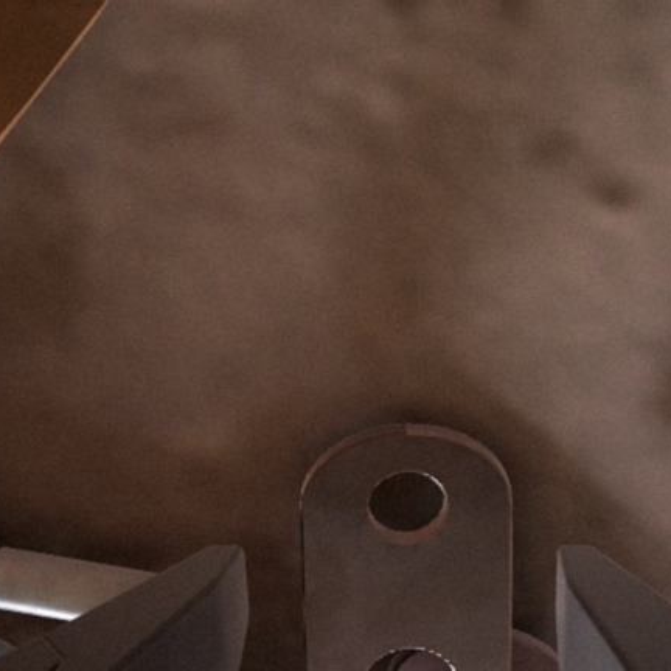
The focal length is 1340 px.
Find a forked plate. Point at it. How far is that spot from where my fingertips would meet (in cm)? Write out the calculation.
Where the fingertips would meet: pixel (401, 570), depth ≈ 16.3 cm
Forked plate: pixel (452, 609), depth ≈ 16.8 cm
Forward = object depth - fingertip depth = 16.8 - 16.3 = 0.5 cm
Right of the fingertips ≈ 0.6 cm
Down from the fingertips ≈ 0.6 cm
Distance = √(forward² + right² + down²) = √(0.5² + 0.6² + 0.6²) = 1.0 cm
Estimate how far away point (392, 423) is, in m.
0.164
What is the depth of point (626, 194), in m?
0.141
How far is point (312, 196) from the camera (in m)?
0.145
